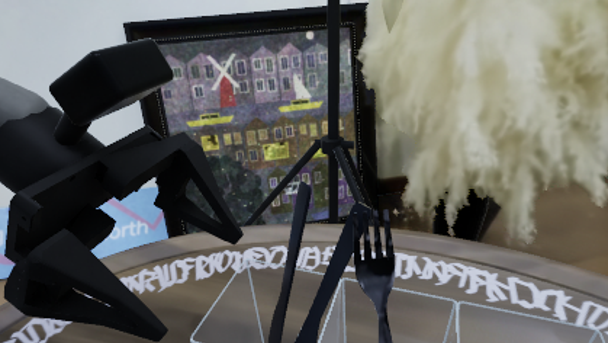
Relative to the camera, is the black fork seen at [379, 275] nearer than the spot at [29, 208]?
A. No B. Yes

A

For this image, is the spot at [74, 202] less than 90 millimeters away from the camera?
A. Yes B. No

B

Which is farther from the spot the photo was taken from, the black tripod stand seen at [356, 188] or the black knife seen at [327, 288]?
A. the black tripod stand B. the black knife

A

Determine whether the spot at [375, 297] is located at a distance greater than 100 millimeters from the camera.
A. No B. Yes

B

